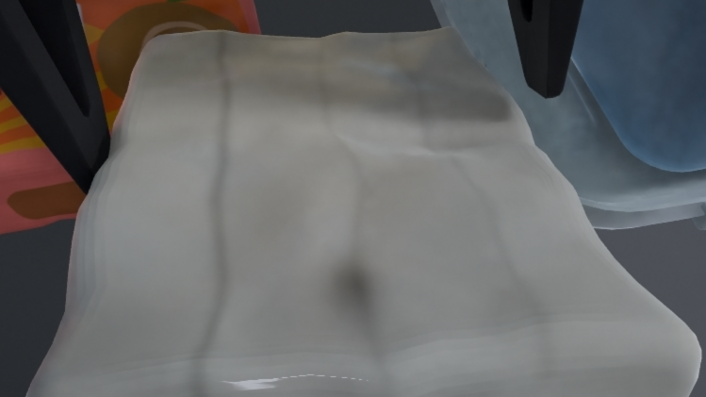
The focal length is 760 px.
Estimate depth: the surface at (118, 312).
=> 4 inches.
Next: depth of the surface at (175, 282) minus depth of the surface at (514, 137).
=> -2 inches.
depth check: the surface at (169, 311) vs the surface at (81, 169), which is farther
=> The surface at (81, 169).
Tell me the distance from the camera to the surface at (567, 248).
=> 4 inches.
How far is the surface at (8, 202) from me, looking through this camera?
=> 8 inches.
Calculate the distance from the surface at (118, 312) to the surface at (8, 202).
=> 5 inches.
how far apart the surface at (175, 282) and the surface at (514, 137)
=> 3 inches.
